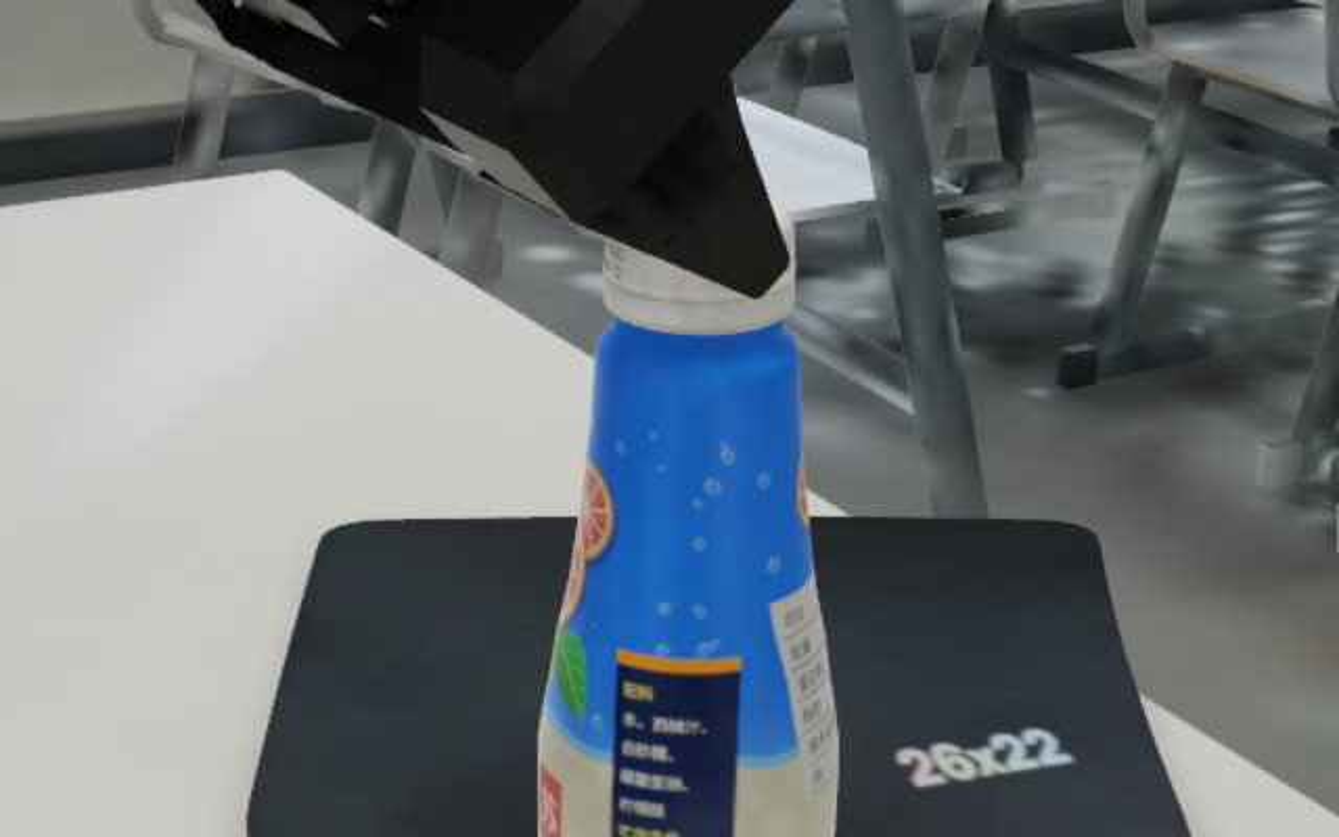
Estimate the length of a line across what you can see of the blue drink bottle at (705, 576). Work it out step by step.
Real span ≈ 5.4 cm
Edges: (569, 576), (813, 576)
Span in pixels = 813 − 569 = 244 px
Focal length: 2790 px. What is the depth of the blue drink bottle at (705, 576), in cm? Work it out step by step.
Depth = focal length × real span / span in pixels = 2790 × 5.4 / 244 = 61.7 cm
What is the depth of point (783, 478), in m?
0.599
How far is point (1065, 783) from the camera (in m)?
0.792
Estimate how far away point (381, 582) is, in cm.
90.9
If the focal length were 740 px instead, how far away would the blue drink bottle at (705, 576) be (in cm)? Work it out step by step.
Depth = focal length × real span / span in pixels = 740 × 5.4 / 244 = 16.4 cm
